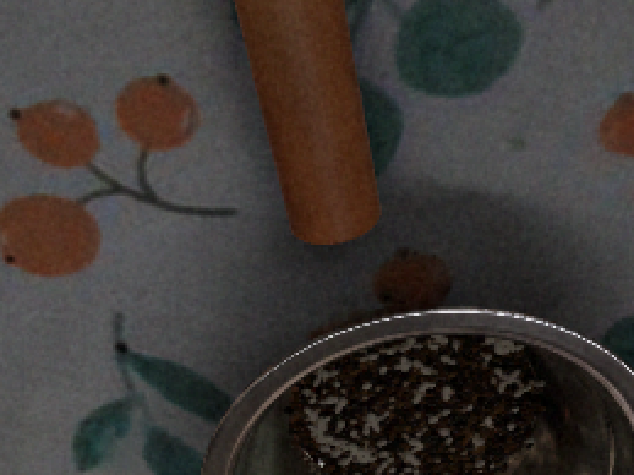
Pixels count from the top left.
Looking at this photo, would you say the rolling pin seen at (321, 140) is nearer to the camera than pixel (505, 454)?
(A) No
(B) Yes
B
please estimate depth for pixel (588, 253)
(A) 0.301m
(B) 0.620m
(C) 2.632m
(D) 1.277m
A
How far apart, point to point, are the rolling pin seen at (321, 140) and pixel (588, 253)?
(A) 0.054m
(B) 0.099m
B
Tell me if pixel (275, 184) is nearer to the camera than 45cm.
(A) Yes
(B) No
A
